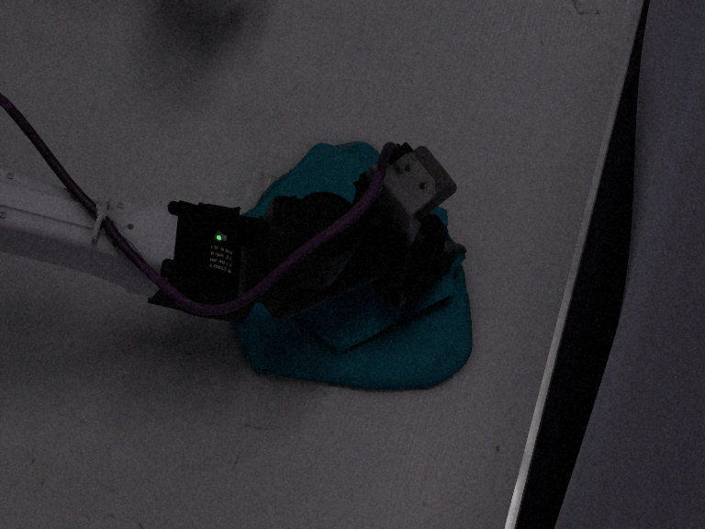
Q: Pixel x=577, y=54 or pixel x=587, y=391, farther from camera? Answer in a sentence.
A: Pixel x=587, y=391 is more distant.
Q: Tell me if pixel x=285, y=28 is nearer to the camera than 0.9 metres. Return a boolean.
A: false
Q: Camera-to-pixel x=489, y=55 range? Tell me briefly.
A: 1.31 metres, roughly.
Q: Pixel x=214, y=327 is how far from the camera? Tell me briefly.
A: 1.15 metres, roughly.
Q: Please give distance of pixel x=73, y=144 from pixel x=346, y=299. Tell me briefly.
A: 0.32 metres or so.
Q: Has pixel x=346, y=299 got more than 3 metres of space between it and the camera? Return a boolean.
A: false
